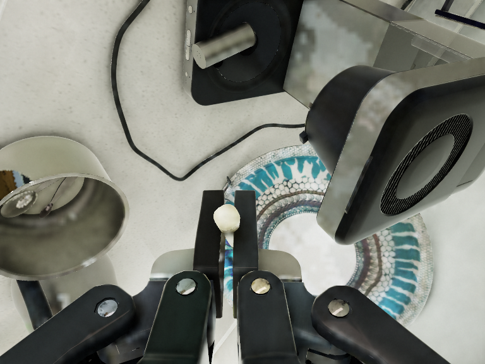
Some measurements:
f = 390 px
* **the power cord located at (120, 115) L/R of the jaws:** left
* **the metal cylinder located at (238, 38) fingertip range (metres):** 0.409
* **the power cord forward distance from tips along the gripper's axis (metres):** 0.360
